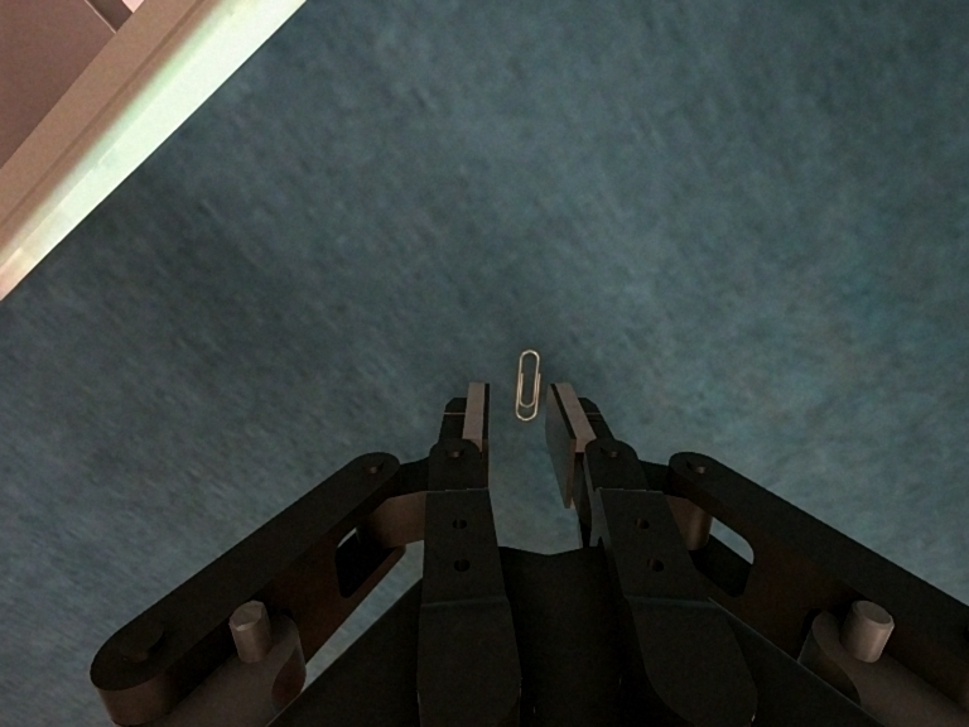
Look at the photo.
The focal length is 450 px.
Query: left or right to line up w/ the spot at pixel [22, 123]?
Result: left
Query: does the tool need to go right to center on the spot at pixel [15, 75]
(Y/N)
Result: N
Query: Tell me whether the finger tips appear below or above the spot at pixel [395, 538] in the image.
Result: above
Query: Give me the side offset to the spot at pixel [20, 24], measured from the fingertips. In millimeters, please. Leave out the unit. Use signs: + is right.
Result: -154
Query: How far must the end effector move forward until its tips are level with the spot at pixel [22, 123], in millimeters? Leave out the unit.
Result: 39
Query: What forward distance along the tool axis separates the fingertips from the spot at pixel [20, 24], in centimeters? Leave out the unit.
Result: 3.9
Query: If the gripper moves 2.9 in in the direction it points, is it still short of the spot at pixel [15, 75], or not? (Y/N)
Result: N
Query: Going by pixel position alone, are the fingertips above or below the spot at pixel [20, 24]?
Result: below
